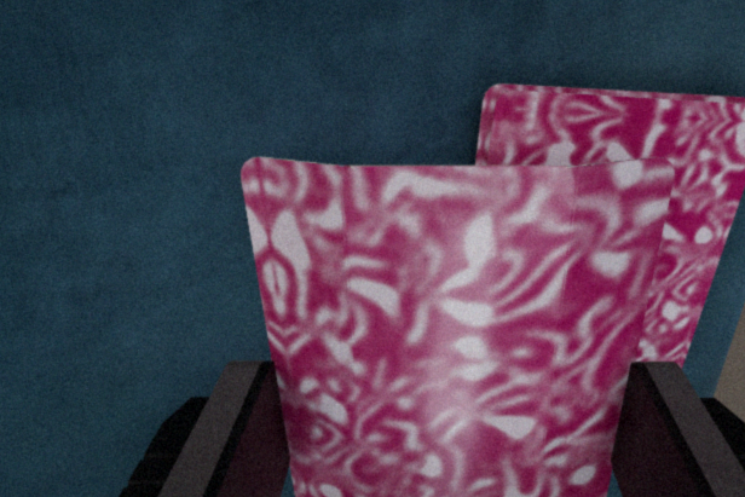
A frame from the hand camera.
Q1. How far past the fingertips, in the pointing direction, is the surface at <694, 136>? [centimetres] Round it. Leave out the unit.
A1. 4

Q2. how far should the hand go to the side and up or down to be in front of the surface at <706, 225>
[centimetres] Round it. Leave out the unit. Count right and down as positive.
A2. (+6, -1)

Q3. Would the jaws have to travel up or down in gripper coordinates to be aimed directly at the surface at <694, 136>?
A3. up

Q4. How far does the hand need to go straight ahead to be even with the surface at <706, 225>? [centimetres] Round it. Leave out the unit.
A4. 4

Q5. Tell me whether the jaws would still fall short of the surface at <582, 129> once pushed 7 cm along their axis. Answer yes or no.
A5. no

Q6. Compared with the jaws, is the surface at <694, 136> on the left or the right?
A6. right

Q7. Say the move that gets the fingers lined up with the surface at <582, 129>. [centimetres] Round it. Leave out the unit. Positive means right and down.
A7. (+3, -4)

